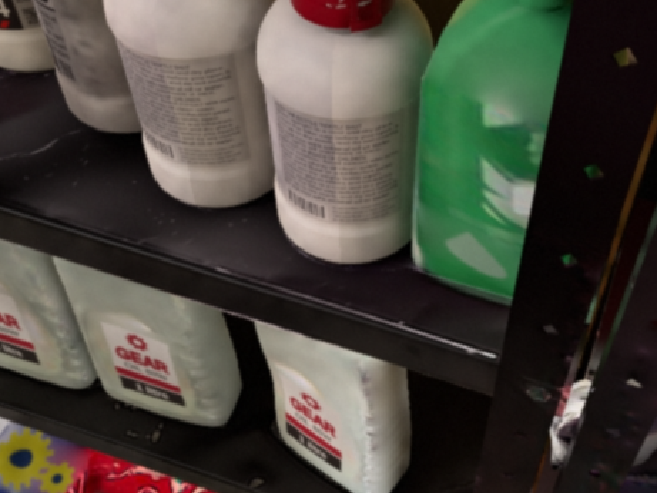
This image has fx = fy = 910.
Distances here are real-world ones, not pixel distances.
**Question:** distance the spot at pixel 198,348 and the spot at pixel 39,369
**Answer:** 18.1 cm.

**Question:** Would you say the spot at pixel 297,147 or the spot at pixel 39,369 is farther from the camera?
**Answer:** The spot at pixel 39,369.

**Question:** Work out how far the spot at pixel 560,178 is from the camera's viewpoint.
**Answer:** 31.7 cm.

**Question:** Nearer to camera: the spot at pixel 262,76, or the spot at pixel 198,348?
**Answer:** The spot at pixel 262,76.

